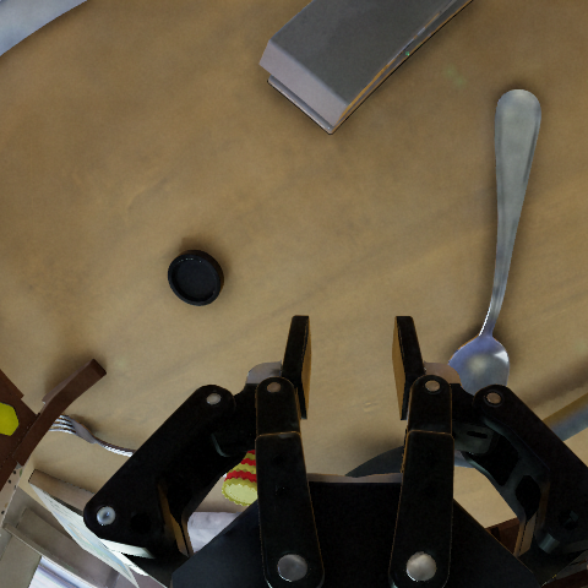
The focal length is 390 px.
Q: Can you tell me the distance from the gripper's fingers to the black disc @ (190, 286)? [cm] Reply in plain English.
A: From the end effector fingertips to the black disc @ (190, 286) it is 9.7 cm.
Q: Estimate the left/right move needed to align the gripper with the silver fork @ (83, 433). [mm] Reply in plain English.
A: To be in line with the silver fork @ (83, 433), the fingertips should slide 235 mm to the left.
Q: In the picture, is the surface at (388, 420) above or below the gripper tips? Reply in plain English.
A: In the picture, the surface at (388, 420) is below the gripper tips.
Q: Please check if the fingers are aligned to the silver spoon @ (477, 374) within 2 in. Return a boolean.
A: False
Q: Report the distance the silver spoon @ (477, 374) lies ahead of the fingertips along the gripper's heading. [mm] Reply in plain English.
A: The forward distance from the fingertips along the approach axis to the silver spoon @ (477, 374) is 38 mm.
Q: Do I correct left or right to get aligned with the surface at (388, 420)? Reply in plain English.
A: To bring the tool in line with the surface at (388, 420), nudge it right.
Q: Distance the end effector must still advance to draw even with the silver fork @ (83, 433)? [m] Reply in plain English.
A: To be level with the silver fork @ (83, 433), the gripper must still advance 0.045 m.
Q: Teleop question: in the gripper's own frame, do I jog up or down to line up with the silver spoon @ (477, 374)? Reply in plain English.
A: For pointing at the silver spoon @ (477, 374), the required vertical shift in the gripper frame is down.
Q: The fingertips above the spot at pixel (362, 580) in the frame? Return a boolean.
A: True.
